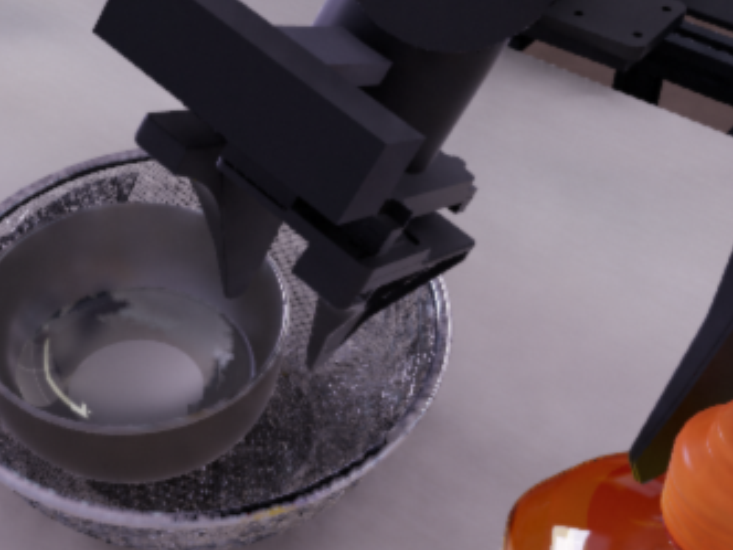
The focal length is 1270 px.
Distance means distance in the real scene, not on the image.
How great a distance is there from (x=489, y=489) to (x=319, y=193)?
273 mm

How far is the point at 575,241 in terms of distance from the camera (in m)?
0.690

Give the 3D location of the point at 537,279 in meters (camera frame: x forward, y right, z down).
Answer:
(0.665, 0.087, 0.002)

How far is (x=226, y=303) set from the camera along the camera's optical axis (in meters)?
0.579

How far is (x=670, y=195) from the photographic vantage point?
2.377 feet

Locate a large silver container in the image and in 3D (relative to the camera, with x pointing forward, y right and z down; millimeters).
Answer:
(325, 489), at (457, -15, 76)

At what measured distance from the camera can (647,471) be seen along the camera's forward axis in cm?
29.3

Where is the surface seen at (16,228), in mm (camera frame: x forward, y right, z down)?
(568, -160, -21)

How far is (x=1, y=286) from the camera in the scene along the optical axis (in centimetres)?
54.3

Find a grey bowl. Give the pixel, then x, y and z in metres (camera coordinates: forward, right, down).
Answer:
[49,330], at (0.564, -0.143, 0.025)

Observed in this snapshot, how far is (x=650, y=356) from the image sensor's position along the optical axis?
62.9 centimetres

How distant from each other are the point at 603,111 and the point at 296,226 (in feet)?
1.458

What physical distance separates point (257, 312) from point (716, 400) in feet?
1.000

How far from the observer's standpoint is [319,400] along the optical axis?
59.2 cm

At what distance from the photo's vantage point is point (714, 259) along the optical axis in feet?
2.250

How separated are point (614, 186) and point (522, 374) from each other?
0.163m
